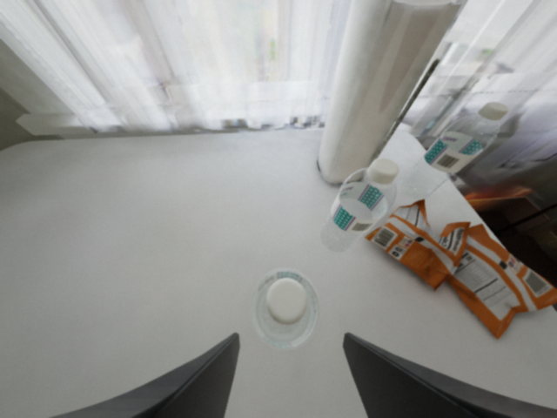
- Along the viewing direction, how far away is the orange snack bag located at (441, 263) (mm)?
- 290 mm.
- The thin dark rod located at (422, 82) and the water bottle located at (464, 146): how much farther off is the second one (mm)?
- The water bottle located at (464, 146) is 37 mm farther back.
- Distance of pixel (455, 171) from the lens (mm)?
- Pixel (455, 171) sits about 311 mm away.
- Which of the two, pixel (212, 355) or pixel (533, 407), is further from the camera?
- That would be pixel (212, 355).
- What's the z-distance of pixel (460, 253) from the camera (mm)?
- I'd say 289 mm.
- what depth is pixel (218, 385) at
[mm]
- 69 mm or so.
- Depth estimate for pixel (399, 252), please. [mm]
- Pixel (399, 252) sits about 304 mm away.
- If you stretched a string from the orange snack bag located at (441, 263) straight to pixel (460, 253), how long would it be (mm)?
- 35 mm
